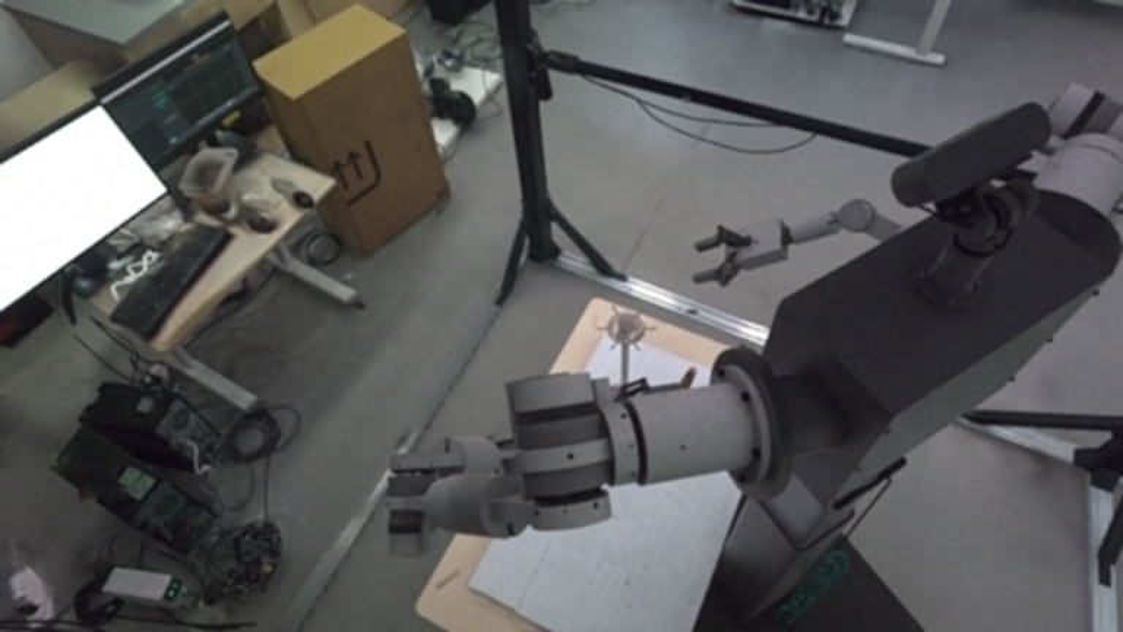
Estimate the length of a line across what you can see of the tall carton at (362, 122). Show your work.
Real size ≈ 86.7 cm
Edge pixels: (315, 28), (412, 220)
Apparent size = √((412 − 315)² + (220 − 28)²) = 215 px
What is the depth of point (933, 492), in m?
2.283
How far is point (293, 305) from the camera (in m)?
2.888
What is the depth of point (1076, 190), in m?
0.851
